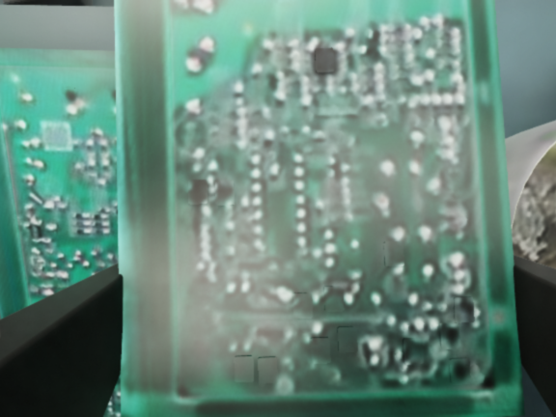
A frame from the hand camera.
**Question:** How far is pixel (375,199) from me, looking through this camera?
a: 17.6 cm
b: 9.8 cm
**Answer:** b: 9.8 cm

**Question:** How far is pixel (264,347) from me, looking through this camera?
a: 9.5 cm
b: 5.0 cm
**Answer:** a: 9.5 cm

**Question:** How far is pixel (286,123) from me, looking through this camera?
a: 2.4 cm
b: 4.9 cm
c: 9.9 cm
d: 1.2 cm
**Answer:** c: 9.9 cm

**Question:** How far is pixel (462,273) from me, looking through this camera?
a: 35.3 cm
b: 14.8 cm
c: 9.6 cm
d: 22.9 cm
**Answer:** c: 9.6 cm

